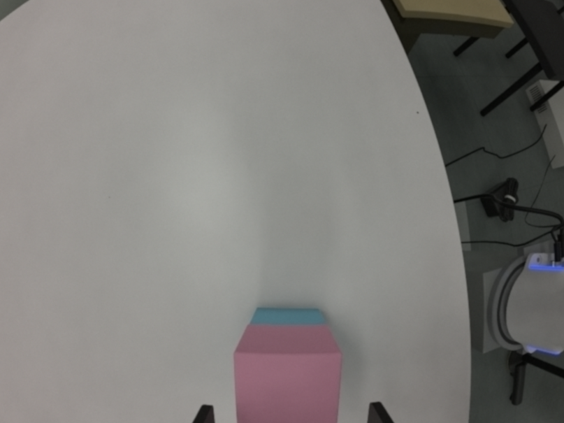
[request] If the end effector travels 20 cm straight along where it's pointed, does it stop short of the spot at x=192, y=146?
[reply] No
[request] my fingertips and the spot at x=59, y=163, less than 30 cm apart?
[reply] No
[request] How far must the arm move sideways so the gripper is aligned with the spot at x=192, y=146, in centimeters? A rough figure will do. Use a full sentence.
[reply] Centering the tool tip on the spot at x=192, y=146 calls for a sideways translation of 10 cm left.
